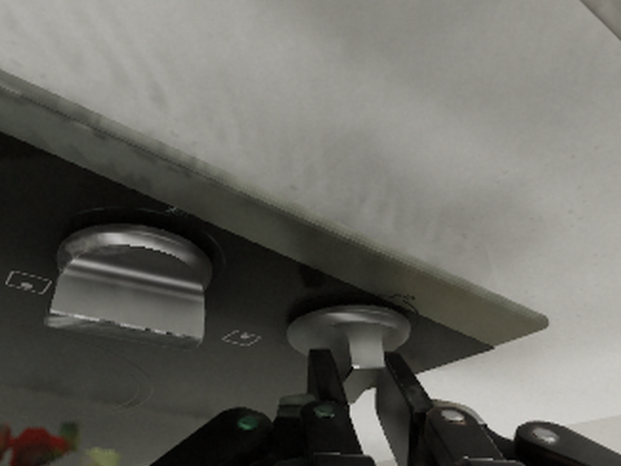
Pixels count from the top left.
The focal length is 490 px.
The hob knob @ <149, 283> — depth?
Around 12.3 cm.
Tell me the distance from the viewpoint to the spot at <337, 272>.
Around 14.4 cm.
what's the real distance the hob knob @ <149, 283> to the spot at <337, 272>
Around 5.3 cm.
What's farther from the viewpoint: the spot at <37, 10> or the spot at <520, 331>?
The spot at <520, 331>.
